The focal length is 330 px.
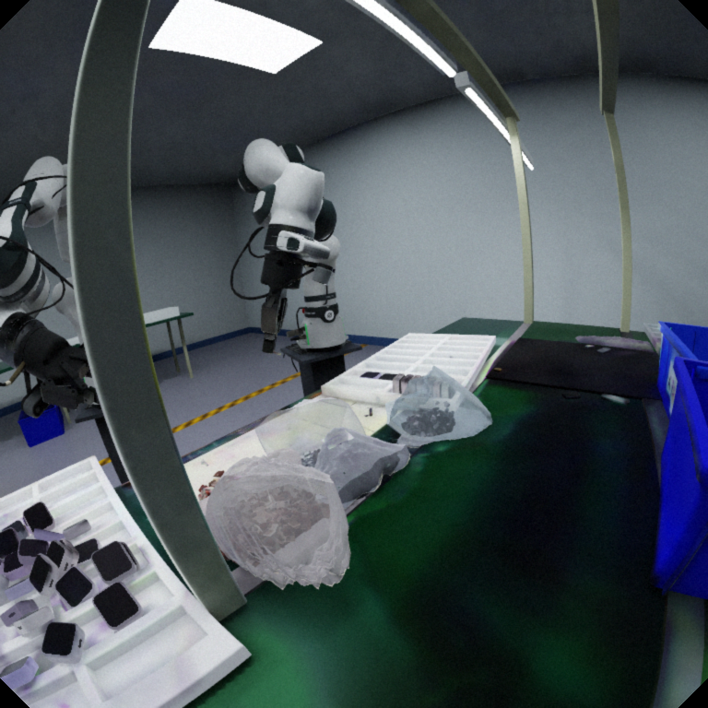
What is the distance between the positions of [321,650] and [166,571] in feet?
0.63

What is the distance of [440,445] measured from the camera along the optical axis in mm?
549

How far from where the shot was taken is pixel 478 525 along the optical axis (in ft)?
1.17

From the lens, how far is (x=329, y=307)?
1112mm

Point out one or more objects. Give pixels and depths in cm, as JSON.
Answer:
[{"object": "upright post", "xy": [102, 193], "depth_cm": 15.0}, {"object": "rounded block", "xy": [78, 585], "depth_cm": 21.8}]

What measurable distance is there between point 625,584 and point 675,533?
8.2 cm

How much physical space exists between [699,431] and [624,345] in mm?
939

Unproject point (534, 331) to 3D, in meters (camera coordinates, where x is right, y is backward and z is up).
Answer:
(0.726, -1.197, 0.091)

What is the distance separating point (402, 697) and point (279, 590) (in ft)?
0.58

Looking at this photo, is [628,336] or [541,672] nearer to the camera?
[541,672]

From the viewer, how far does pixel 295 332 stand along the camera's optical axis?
1193 millimetres

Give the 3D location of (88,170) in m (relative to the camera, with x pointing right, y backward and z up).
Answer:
(-0.167, -0.138, 0.116)

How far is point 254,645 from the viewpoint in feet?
0.72

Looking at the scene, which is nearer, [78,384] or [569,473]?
[78,384]

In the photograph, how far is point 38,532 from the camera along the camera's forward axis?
253 mm

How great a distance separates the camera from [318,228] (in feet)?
2.15

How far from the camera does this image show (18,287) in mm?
319
